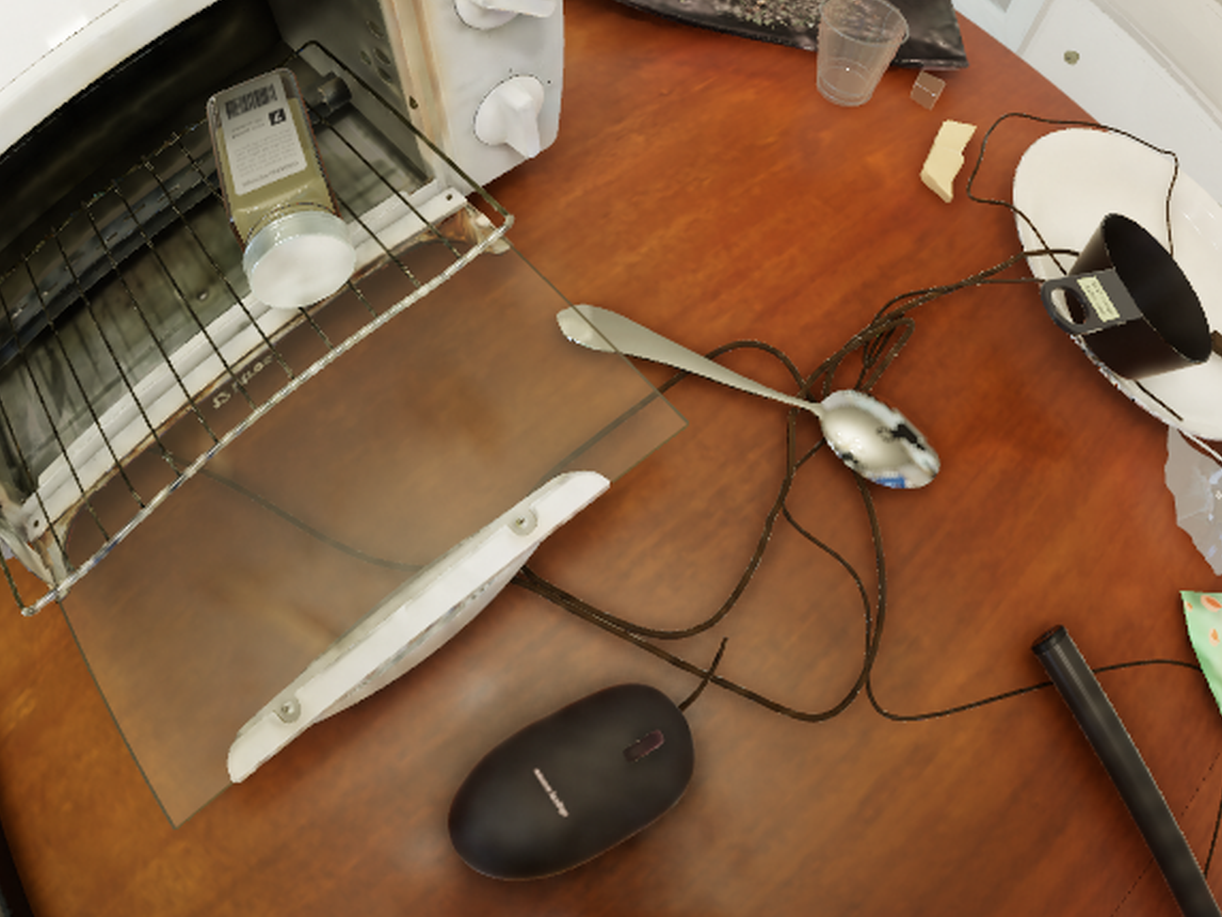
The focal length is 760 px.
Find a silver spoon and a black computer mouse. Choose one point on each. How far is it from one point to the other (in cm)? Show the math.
Silver spoon: at (890, 438), depth ≈ 33.6 cm
Black computer mouse: at (555, 807), depth ≈ 27.3 cm
Difference across the image ≈ 21.0 cm
Depth difference = 33.6 - 27.3 = 6.3 cm
Total distance = √(difference across the image² + depth difference²) = √(21.0² + 6.3²) = 21.9 cm
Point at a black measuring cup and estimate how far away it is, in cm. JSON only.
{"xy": [1135, 276], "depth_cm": 33.7}
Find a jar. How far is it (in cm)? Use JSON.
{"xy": [282, 184], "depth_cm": 24.8}
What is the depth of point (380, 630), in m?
0.284
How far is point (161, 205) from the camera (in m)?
0.327
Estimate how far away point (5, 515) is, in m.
0.281
